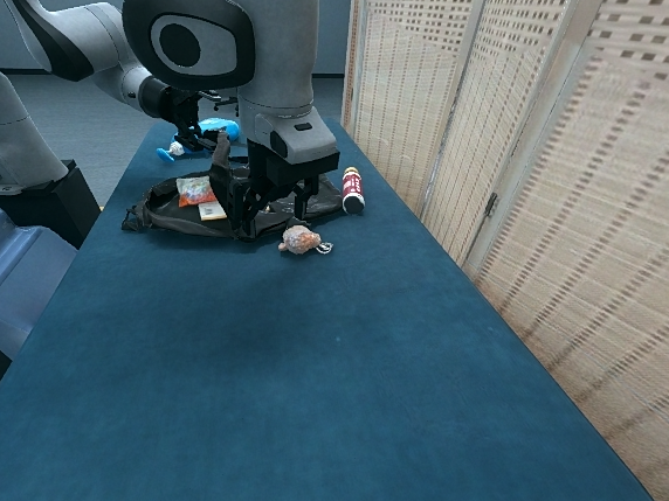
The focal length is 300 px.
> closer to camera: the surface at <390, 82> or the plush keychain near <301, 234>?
Comparing the surface at <390, 82> and the plush keychain near <301, 234>, the smaller distance from the camera belongs to the plush keychain near <301, 234>.
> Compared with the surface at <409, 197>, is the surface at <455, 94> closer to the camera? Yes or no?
Yes
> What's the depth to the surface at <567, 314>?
The picture puts the surface at <567, 314> at a depth of 0.532 m.
